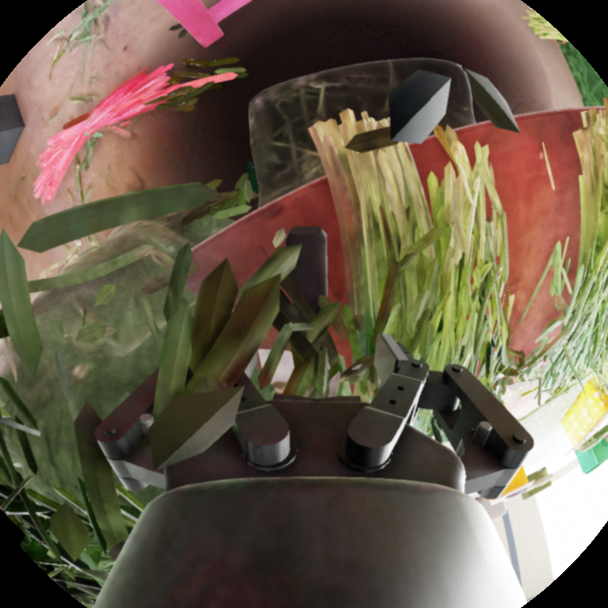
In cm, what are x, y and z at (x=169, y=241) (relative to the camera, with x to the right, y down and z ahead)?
(-21.2, -9.8, 36.2)

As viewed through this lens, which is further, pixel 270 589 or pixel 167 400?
pixel 167 400

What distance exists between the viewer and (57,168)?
0.318 metres

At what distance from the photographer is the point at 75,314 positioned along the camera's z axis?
178 millimetres

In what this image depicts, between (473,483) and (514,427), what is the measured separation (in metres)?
0.024

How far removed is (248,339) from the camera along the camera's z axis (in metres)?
0.077

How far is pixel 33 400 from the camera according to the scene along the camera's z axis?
10.2cm

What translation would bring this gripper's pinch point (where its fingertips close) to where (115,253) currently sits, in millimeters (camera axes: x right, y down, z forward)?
(-251, -91, 114)

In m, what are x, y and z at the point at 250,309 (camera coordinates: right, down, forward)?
(-0.016, 0.002, 0.077)

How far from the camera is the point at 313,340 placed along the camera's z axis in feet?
0.604

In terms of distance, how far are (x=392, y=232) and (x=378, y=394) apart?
4.73 inches

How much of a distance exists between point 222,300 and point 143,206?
0.057 m

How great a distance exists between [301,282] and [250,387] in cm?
10.5

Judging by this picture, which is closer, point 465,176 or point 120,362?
point 465,176

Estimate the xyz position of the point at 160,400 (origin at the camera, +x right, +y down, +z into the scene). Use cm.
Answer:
(-4.6, 3.0, 6.9)

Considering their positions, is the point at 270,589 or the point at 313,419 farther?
the point at 313,419

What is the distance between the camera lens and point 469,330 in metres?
0.174

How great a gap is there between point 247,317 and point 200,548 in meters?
0.064

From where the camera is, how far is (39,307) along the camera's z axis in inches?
6.19

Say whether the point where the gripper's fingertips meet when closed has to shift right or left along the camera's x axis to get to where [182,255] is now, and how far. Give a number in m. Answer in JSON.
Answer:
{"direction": "left", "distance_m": 0.068}

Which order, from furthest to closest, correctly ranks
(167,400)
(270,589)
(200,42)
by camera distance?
(200,42)
(167,400)
(270,589)

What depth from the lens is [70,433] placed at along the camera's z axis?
0.313ft

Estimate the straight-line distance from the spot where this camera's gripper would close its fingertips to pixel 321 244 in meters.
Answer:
0.063

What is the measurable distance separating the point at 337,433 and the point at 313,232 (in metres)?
0.122

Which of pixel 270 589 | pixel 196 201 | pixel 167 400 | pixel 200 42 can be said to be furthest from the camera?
pixel 200 42

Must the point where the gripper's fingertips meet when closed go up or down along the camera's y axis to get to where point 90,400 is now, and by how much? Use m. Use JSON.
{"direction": "down", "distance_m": 0.035}

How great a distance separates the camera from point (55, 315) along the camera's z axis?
6.42 inches
